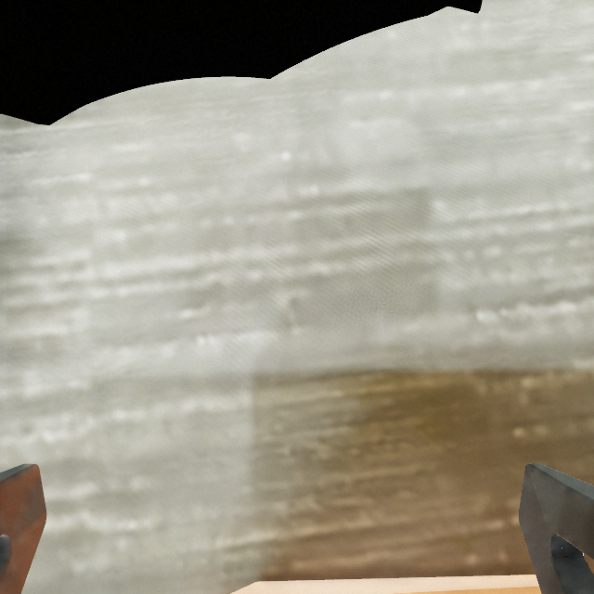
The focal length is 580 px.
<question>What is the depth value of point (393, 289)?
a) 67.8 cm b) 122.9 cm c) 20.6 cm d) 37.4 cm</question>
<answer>d)</answer>
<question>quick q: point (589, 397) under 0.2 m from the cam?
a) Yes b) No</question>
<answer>b)</answer>
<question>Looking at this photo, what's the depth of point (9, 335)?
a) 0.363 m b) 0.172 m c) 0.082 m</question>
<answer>a)</answer>
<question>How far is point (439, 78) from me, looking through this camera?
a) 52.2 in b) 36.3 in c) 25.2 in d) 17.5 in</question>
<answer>d)</answer>
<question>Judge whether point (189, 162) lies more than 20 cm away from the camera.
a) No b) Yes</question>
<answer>b)</answer>
